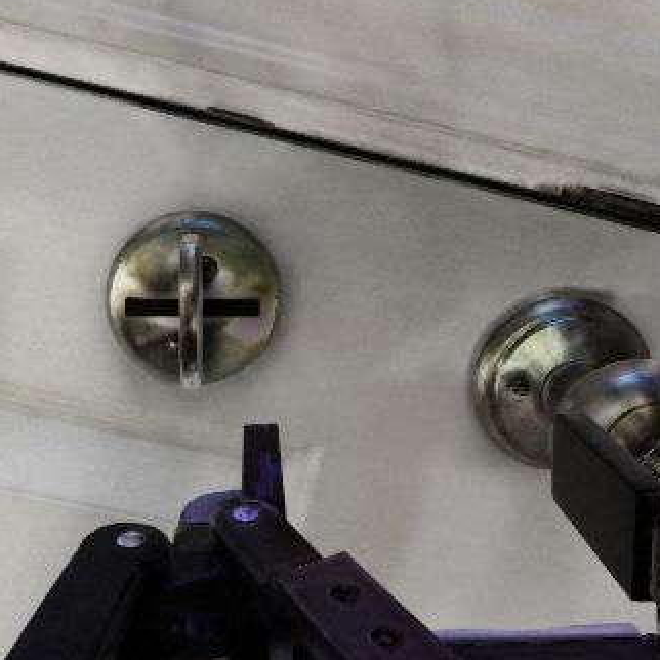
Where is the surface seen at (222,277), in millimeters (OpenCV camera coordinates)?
(-37, -18, 232)

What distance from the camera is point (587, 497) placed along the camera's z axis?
15.3 centimetres

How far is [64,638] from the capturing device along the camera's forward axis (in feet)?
0.30

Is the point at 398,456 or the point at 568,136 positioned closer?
the point at 568,136

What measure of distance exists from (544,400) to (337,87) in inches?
5.17

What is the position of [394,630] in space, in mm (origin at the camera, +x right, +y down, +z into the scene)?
(7, 35, 87)

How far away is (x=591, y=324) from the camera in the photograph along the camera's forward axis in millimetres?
257

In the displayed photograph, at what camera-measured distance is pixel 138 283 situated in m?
0.23

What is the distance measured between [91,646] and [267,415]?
0.17 meters

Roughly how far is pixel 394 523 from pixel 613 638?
186mm

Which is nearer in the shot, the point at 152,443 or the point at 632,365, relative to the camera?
the point at 632,365

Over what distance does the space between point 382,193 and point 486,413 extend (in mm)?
89

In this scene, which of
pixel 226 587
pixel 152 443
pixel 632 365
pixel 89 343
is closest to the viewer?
pixel 226 587

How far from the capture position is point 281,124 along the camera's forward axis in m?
0.23

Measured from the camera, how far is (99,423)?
264mm

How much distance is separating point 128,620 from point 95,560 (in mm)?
11

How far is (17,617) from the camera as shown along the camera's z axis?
272mm

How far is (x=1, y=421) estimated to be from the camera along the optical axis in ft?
0.84

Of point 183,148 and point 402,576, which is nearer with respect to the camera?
point 183,148

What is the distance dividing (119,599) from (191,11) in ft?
0.57

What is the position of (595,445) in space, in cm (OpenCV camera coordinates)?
(5.3, 2.3, 15.0)

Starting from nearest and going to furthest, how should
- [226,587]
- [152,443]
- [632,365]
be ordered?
1. [226,587]
2. [632,365]
3. [152,443]

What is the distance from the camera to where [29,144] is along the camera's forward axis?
0.733ft
